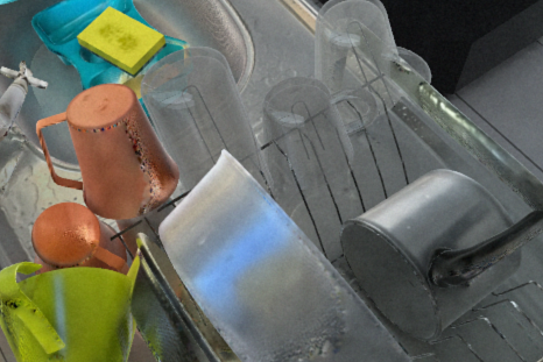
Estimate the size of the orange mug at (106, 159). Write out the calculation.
Physical span ≈ 10.7 cm
Edge pixels: (72, 99), (139, 215)
Span in pixels = √((139 - 72)² + (215 - 99)²) = 134 px
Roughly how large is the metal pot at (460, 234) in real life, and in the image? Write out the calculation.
Physical span ≈ 11.5 cm
Edge pixels: (404, 187), (491, 292)
Span in pixels = √((491 - 404)² + (292 - 187)²) = 136 px
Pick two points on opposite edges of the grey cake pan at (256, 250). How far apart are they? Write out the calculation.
Physical span ≈ 7.7 cm
Edge pixels: (236, 355), (337, 271)
Span in pixels = √((337 - 236)² + (355 - 271)²) = 131 px
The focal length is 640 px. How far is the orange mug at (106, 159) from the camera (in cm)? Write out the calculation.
Depth = focal length × physical span / span in pixels = 640 × 10.7 / 134 = 51.1 cm
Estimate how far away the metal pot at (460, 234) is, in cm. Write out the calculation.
Depth = focal length × physical span / span in pixels = 640 × 11.5 / 136 = 54.1 cm
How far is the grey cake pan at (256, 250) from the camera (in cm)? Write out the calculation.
Depth = focal length × physical span / span in pixels = 640 × 7.7 / 131 = 37.6 cm
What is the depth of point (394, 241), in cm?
52.6
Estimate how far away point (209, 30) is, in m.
0.947
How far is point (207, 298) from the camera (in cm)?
38.2
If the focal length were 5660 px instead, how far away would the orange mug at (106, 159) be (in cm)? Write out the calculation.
Depth = focal length × physical span / span in pixels = 5660 × 10.7 / 134 = 452.0 cm
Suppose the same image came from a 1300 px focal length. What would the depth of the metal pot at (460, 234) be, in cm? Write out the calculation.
Depth = focal length × physical span / span in pixels = 1300 × 11.5 / 136 = 109.9 cm
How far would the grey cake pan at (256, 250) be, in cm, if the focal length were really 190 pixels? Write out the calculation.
Depth = focal length × physical span / span in pixels = 190 × 7.7 / 131 = 11.2 cm
